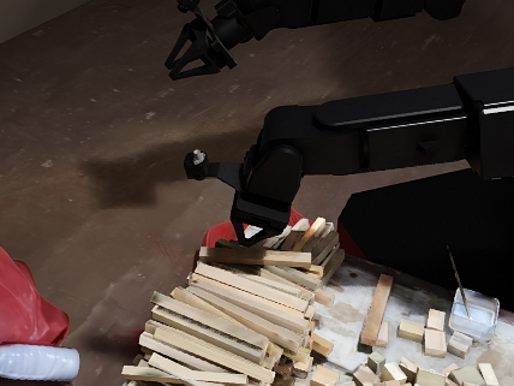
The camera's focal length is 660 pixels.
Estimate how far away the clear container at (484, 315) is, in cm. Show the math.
True size ≈ 5.9 cm
Edges: (451, 310), (496, 323)
Size in the image = √((496 - 451)² + (323 - 310)²) = 47 px
Depth = focal length · true size / size in the image = 660 · 5.9 / 47 = 82.9 cm
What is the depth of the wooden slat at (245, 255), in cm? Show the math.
True size ≈ 15.1 cm
Edges: (199, 253), (311, 260)
Size in the image = √((311 - 199)² + (260 - 253)²) = 112 px
Depth = focal length · true size / size in the image = 660 · 15.1 / 112 = 89.0 cm
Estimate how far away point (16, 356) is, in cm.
120.3
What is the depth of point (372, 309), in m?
0.895
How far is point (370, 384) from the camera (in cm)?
80.7
